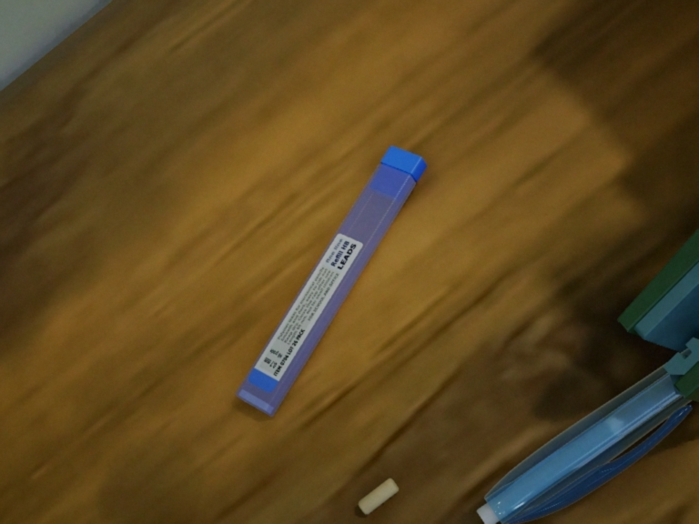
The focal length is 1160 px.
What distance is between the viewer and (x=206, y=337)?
30.5 cm

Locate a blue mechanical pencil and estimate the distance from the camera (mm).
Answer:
(552, 481), 232 mm

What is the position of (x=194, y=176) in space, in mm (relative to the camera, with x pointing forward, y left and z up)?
(331, 44, 24)

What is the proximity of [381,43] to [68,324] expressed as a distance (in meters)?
0.118

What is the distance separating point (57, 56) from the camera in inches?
14.81

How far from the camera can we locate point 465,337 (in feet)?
0.905

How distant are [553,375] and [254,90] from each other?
0.129m

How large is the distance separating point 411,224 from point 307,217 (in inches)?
1.20

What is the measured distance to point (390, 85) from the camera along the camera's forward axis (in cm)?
31.8

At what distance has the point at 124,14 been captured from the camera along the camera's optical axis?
0.373 metres

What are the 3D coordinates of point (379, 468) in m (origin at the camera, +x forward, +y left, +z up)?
(0.270, -0.007, -0.048)

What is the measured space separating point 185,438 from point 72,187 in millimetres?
96

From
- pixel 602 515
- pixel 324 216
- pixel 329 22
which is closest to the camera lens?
pixel 602 515

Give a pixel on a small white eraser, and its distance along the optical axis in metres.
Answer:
[390,488], 0.263 metres

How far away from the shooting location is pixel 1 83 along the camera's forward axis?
385 mm

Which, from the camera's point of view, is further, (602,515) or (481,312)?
(481,312)

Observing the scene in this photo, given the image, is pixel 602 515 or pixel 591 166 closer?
pixel 602 515

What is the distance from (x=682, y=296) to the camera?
0.722 feet

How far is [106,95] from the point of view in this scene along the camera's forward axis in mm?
359

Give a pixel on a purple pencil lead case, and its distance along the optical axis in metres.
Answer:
(267, 387), 0.284 metres

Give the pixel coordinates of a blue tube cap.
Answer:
(400, 157)
